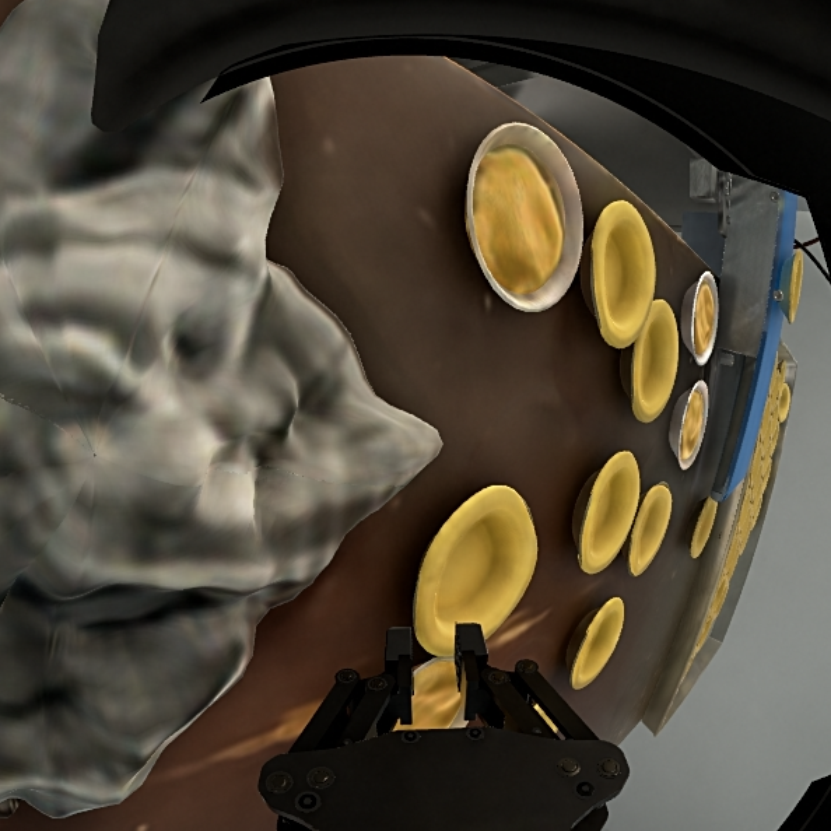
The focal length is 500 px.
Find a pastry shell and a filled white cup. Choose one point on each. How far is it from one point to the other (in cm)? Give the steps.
Pastry shell: pixel (495, 522), depth ≈ 21.5 cm
Filled white cup: pixel (535, 251), depth ≈ 17.7 cm
Offset in the image plane ≈ 10.7 cm
Depth offset = 21.5 − 17.7 = 3.8 cm
Straight-line distance = √(offset in the image plane² + depth offset²) = √(10.7² + 3.8²) = 11.4 cm
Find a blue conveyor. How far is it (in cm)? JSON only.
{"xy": [770, 353], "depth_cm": 40.4}
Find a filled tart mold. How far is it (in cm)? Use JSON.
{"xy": [697, 328], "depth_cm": 32.3}
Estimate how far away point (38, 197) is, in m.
0.061
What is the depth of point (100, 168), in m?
0.069
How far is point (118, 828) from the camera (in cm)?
13.0
